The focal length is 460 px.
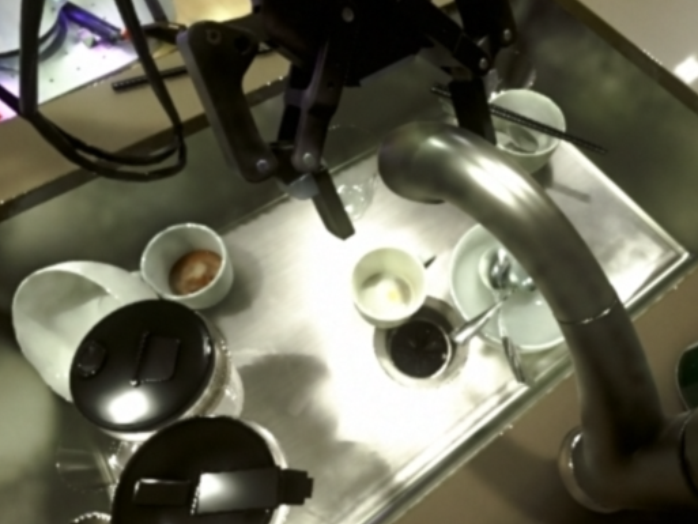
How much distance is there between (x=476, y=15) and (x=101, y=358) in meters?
0.331

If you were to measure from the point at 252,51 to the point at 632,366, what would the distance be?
21.0 cm

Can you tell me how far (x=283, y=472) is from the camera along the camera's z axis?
12.62 inches

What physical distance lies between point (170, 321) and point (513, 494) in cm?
27.5

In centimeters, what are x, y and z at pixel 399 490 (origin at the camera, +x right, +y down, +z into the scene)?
(6.0, 23.2, 48.5)

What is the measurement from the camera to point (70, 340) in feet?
1.822

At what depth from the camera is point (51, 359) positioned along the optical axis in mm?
543

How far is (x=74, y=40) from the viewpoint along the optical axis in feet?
2.539

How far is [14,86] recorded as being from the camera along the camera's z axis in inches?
29.07

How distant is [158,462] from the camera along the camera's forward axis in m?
0.326

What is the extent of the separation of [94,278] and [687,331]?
20.33 inches

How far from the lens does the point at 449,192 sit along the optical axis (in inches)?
8.50

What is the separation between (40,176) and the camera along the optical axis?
450 millimetres

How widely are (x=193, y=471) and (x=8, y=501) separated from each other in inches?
6.69

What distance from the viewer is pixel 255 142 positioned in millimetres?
181

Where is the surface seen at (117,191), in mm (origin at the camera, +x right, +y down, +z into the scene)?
(-227, -76, 507)

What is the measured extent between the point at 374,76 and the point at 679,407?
333 millimetres

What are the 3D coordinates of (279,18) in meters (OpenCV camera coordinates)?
(-0.023, -0.091, 0.171)
